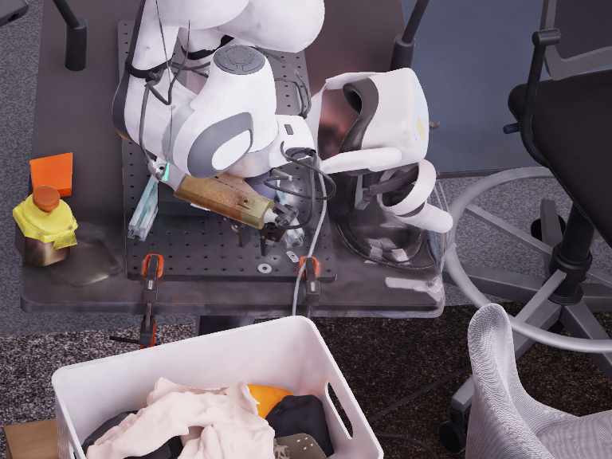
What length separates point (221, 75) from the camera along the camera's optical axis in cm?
249.9

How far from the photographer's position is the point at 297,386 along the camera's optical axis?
2811mm

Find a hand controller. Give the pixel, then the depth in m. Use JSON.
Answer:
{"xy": [406, 209], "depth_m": 2.804}

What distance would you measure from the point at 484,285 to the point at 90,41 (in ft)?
3.547

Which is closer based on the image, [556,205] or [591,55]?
[591,55]

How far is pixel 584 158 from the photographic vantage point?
3.565 meters

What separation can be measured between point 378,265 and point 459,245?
4.310ft

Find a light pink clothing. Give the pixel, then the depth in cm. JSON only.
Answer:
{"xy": [237, 426], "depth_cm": 260.3}

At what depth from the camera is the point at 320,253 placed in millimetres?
2843

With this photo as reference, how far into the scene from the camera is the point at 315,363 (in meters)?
2.732

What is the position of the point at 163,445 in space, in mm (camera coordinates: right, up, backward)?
(-190, -288, -2607)

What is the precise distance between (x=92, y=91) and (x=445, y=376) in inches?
43.36

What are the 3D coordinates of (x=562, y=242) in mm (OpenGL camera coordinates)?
(495, -25, -3751)

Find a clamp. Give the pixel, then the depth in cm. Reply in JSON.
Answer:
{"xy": [310, 264], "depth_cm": 279.4}

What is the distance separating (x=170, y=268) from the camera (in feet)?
9.149

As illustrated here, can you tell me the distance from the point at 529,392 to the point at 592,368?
0.159 meters

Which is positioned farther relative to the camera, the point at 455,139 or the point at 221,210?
the point at 455,139

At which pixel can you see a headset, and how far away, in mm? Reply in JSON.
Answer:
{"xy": [386, 135], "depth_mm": 2758}

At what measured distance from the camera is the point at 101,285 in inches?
108.82

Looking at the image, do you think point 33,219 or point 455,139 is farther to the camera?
point 455,139

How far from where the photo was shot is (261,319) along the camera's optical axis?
3.911m
